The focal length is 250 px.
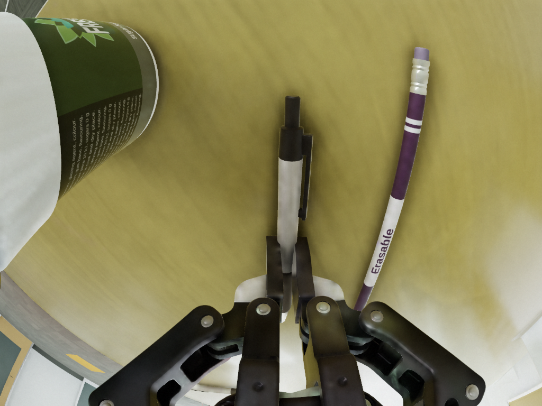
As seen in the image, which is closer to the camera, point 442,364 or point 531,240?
point 442,364

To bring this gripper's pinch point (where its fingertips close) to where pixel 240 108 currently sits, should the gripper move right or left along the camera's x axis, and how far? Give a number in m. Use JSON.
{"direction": "left", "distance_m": 0.020}

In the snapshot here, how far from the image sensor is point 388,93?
0.282 feet

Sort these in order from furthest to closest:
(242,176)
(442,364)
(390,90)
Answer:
(242,176) → (390,90) → (442,364)

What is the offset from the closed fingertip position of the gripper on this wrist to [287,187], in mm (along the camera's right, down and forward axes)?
(-1, -31, -29)

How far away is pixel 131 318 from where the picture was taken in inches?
7.16

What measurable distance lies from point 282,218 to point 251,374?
65mm

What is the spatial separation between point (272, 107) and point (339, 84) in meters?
0.027

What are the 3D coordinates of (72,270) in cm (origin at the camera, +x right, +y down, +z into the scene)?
(-16.0, 5.5, 15.2)

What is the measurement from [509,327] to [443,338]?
0.650ft

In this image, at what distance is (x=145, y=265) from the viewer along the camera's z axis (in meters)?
0.141

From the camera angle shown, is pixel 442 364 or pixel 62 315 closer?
pixel 442 364

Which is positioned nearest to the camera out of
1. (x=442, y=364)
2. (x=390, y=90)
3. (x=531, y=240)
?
(x=442, y=364)

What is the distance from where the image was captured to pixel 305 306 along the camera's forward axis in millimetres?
90

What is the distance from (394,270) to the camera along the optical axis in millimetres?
140

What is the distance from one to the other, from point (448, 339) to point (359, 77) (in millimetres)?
307

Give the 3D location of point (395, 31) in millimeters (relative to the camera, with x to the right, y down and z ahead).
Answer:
(48, -66, 72)

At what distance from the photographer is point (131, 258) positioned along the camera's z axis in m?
0.138

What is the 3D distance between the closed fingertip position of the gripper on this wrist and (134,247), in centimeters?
9.0

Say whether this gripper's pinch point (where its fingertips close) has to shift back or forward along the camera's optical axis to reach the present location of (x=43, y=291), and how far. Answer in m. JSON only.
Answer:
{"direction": "forward", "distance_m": 0.052}

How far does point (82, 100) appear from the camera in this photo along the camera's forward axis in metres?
0.043

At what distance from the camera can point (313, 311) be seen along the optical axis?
8.1 centimetres

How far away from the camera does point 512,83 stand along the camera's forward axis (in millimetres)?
74

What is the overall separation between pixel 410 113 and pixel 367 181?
3.7cm

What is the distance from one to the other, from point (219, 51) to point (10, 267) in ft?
1.050

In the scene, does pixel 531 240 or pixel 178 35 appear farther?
pixel 531 240

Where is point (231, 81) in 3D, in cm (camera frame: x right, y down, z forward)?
(-1.5, -4.6, 8.6)
